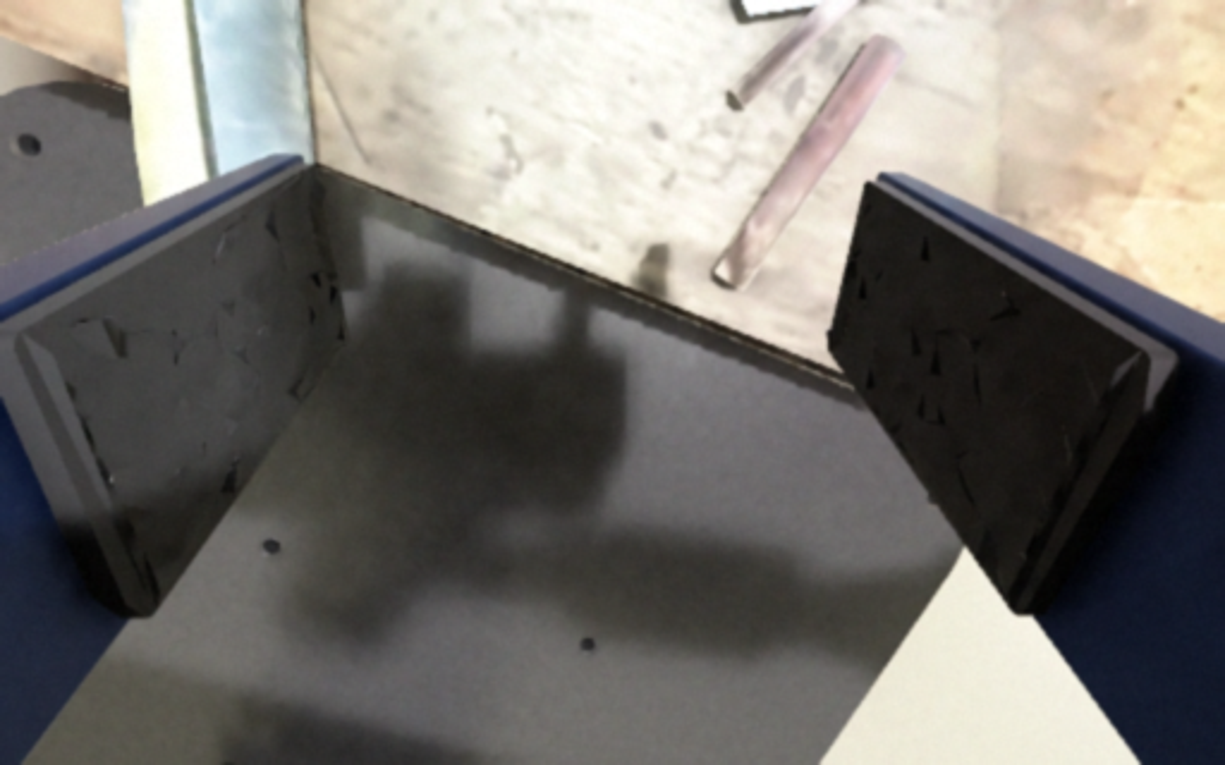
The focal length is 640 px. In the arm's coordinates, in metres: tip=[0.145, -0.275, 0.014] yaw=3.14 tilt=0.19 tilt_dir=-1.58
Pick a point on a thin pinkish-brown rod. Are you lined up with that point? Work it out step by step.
Thin pinkish-brown rod: at (833, 8)
Where the gripper would land: (588, 211)
Error right in the picture ≈ 0.058 m
Error up in the picture ≈ 0.049 m
Picture right, in the arm's axes = (cos(yaw), sin(yaw)) = (cos(3.14), sin(3.14)) = (-1.000, 0.002)
Picture up, in the arm's axes = (-sin(yaw), cos(yaw)) = (-0.002, -1.000)
Move = error right × picture right + error up × picture up = 0.058 × (-1.000, 0.002) + 0.049 × (-0.002, -1.000) = (-0.058, -0.049) m
Target = tip + move = (0.145, -0.275) + (-0.058, -0.049) = (0.087, -0.324) m
Distance to move = √((-0.058)² + (-0.049)²) = 0.076 m
Lined up (within 0.02 m)? 0.076 ≥ 0.02, so no
